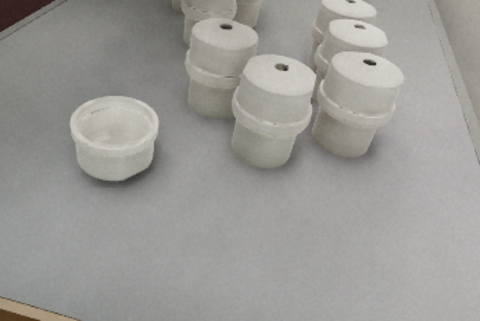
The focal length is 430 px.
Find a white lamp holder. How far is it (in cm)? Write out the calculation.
Pixel: (358, 82)
Opposite edges: (326, 76), (395, 99)
Size in the image = √((395 - 326)² + (99 - 76)²) = 73 px
True size ≈ 4.4 cm
Depth = focal length × true size / size in the image = 430 × 4.4 / 73 = 25.9 cm
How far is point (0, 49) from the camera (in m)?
0.36
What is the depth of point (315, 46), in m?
0.38
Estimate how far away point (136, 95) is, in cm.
32.7
